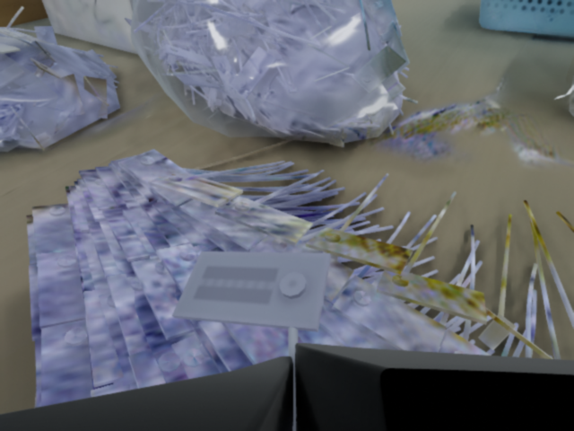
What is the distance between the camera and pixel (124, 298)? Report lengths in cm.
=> 12.8
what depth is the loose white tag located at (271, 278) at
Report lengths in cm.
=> 9.0
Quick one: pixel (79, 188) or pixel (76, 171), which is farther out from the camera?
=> pixel (76, 171)
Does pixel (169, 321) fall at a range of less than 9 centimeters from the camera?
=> No
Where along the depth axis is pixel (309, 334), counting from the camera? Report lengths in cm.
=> 12.6
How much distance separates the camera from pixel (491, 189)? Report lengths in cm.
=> 28.8
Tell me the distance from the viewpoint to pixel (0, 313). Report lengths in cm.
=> 20.0
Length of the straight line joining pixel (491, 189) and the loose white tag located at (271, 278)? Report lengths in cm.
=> 26.3
